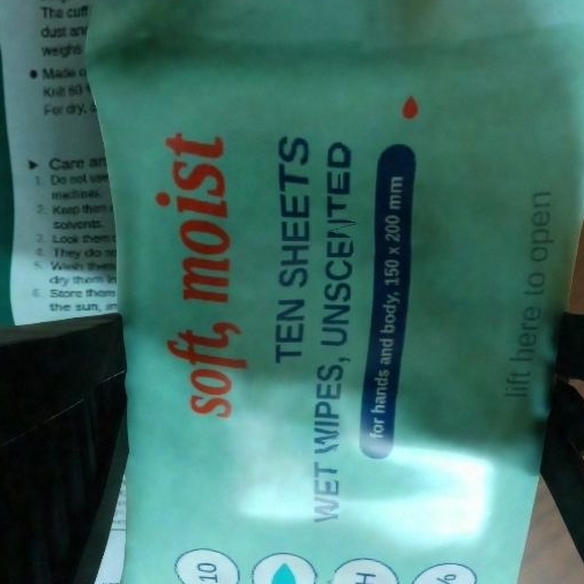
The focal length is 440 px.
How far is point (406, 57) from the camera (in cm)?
6.4
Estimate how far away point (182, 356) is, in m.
0.070
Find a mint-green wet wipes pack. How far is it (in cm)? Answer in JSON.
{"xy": [327, 109], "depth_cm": 6.1}
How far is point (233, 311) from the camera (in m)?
0.066
